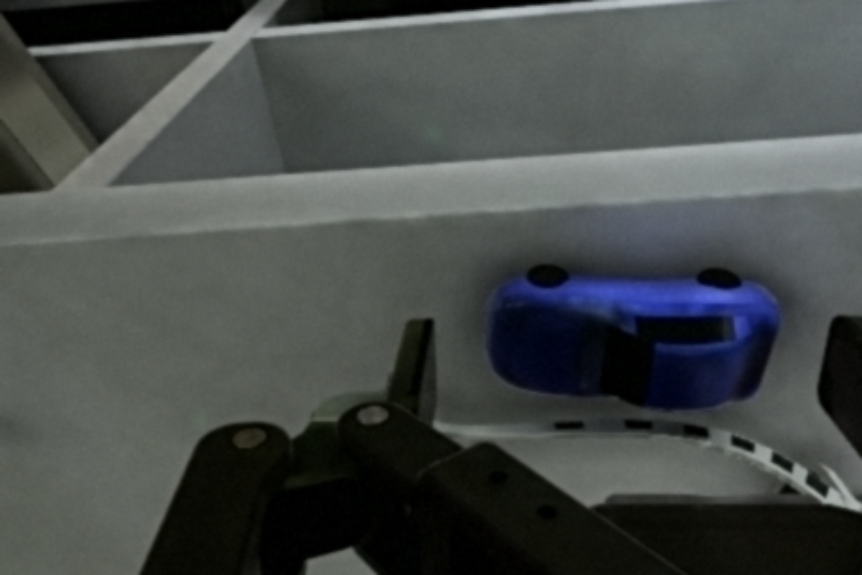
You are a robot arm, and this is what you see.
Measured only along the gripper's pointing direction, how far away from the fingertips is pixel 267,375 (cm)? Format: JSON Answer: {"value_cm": 1.7}
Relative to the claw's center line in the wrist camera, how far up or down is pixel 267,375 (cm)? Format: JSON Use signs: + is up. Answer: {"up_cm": -2.2}
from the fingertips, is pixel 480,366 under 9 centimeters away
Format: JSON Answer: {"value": true}
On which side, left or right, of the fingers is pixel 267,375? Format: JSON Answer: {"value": "left"}
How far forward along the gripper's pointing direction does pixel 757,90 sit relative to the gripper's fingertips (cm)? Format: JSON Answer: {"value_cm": 20.2}
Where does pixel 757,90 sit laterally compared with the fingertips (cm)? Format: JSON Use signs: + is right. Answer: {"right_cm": 9.6}
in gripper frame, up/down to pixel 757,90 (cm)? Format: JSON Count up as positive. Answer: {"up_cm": 2.9}
